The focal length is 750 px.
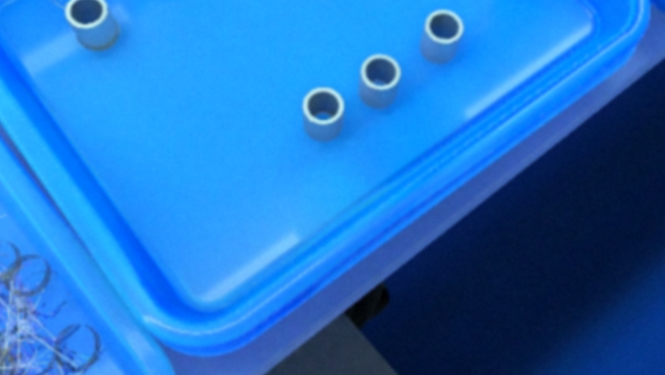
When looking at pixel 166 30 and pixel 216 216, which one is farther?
pixel 166 30

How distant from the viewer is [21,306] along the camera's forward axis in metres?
0.454

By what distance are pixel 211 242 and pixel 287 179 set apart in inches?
2.36

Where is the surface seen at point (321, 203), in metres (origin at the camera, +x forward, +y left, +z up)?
(0.468, 0.006, -0.010)

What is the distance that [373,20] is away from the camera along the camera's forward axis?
511mm

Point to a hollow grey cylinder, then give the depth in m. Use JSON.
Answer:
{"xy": [330, 103], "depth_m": 0.471}

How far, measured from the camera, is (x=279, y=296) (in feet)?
1.365

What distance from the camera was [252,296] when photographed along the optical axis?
426mm

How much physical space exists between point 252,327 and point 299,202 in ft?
0.294

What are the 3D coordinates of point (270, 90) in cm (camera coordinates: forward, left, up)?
(49.2, 3.9, 6.3)

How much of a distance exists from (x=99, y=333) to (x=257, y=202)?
0.116 metres

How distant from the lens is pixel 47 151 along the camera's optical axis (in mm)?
442

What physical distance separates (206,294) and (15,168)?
129mm

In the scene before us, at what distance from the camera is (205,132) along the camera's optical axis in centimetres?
48.2

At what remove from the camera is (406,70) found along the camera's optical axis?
1.636ft

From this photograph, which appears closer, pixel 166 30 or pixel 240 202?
pixel 240 202

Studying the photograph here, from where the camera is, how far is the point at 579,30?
512 millimetres
